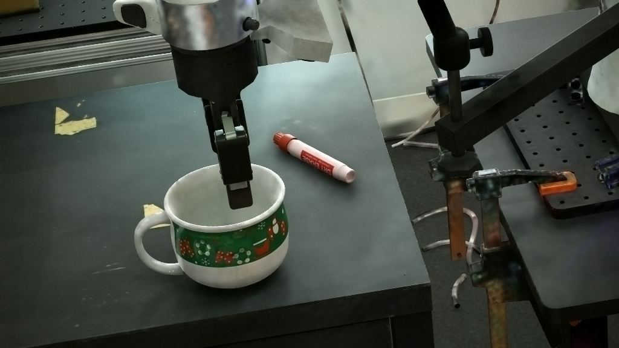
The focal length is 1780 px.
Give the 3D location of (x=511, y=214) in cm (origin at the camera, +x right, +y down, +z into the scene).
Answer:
(20.7, 4.2, 182.6)

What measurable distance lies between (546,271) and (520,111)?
530mm

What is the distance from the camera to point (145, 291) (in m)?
1.775

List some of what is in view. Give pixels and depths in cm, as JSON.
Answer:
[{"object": "white green mug", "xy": [207, 248], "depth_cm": 171.1}, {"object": "red white marker", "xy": [312, 159], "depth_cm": 192.9}]

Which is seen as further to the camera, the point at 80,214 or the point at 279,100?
the point at 279,100

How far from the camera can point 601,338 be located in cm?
204.4

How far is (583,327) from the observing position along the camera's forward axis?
2033 mm

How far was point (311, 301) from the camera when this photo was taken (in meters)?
1.731

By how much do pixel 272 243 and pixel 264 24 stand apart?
25.6 cm

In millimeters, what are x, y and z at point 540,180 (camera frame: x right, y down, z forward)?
(237, 7, 1829)

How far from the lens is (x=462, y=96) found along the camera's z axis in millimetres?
2048

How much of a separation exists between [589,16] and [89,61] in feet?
2.009

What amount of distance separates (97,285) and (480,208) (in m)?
1.499

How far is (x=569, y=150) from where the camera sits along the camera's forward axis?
189.7cm

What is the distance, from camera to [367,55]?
3349 millimetres

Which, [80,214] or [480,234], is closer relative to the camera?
[80,214]

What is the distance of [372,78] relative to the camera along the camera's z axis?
3.376 m
